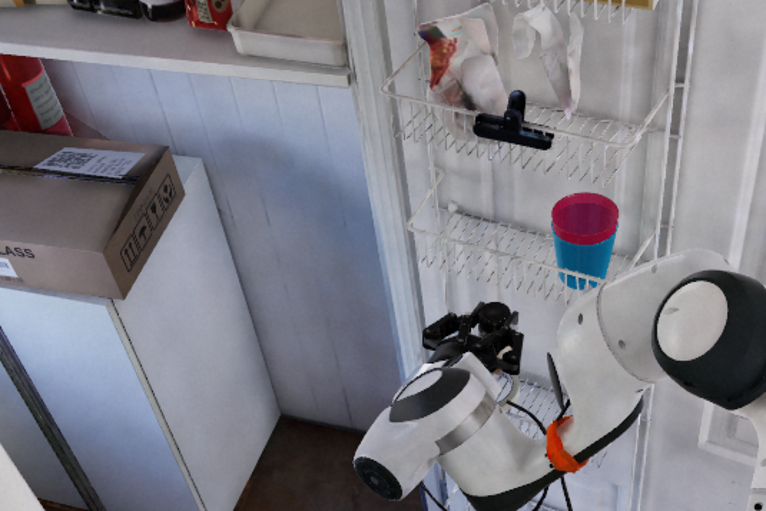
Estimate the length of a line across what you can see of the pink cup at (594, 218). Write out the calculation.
Actual size ≈ 7.6 cm
Edges: (552, 218), (618, 218)
Apparent size = 618 - 552 = 66 px
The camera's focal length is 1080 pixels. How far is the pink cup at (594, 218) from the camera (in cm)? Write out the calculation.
Distance = focal length · actual size / apparent size = 1080 · 7.6 / 66 = 124.4 cm
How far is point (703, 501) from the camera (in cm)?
164.3
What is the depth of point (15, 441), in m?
2.343
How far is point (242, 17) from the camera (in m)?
1.483
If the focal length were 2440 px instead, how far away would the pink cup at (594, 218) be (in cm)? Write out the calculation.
Distance = focal length · actual size / apparent size = 2440 · 7.6 / 66 = 281.0 cm
